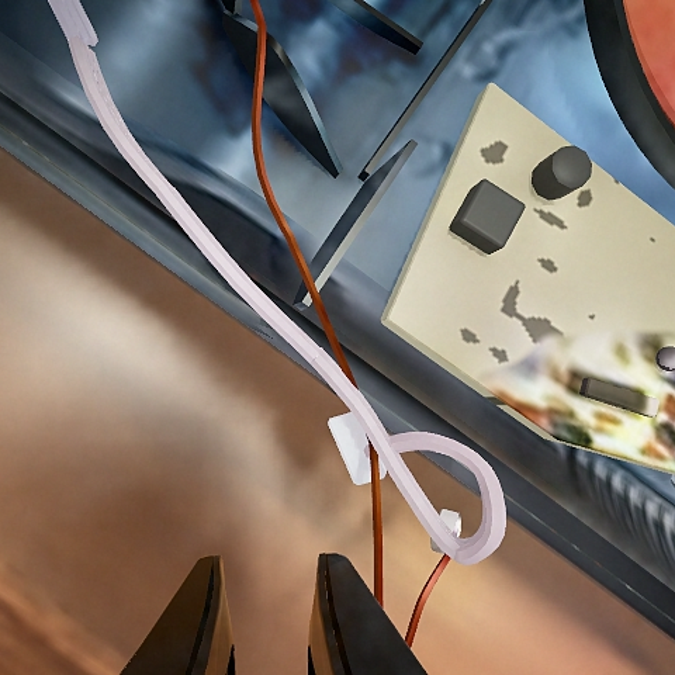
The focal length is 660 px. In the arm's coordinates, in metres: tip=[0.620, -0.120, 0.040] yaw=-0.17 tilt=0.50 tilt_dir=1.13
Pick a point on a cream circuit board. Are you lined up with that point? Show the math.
Cream circuit board: pixel (533, 231)
Where the gripper would land: (229, 501)
Gap right in the picture ≈ 0.071 m
Gap up in the picture ≈ 0.064 m
Picture right, in the arm's axes = (cos(yaw), sin(yaw)) = (cos(-0.17), sin(-0.17)) = (0.986, -0.169)
Picture up, in the arm's axes = (-sin(yaw), cos(yaw)) = (0.169, 0.986)
Move = gap right · picture right + gap up · picture up = 0.071 · (0.986, -0.169) + 0.064 · (0.169, 0.986) = (0.081, 0.051) m
Goal = tip + move = (0.620, -0.120) + (0.081, 0.051) = (0.701, -0.069) m
Distance to move = √(0.081² + 0.051²) = 0.096 m
Lined up (within 0.02 m)? 0.096 ≥ 0.02, so no
